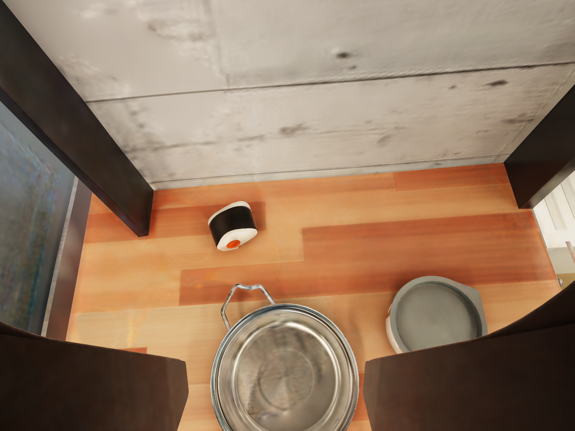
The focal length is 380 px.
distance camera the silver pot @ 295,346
In this image, the depth of the silver pot @ 295,346 is roughly 11.2 inches.

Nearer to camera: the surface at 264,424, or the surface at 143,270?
Of the surface at 264,424 and the surface at 143,270, nearest the camera position is the surface at 264,424.

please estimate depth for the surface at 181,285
The surface at 181,285 lies at roughly 12.1 inches from the camera.

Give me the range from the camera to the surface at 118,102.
From the viewpoint of this photo, the surface at 118,102 is 9.4 inches away.

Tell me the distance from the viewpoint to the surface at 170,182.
The camera is separated from the surface at 170,182 by 13.1 inches.

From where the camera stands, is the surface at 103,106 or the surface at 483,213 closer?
Comparing the surface at 103,106 with the surface at 483,213, the nearer to the camera is the surface at 103,106.

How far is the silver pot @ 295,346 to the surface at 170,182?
The distance separating the silver pot @ 295,346 and the surface at 170,182 is roughly 7.0 inches.

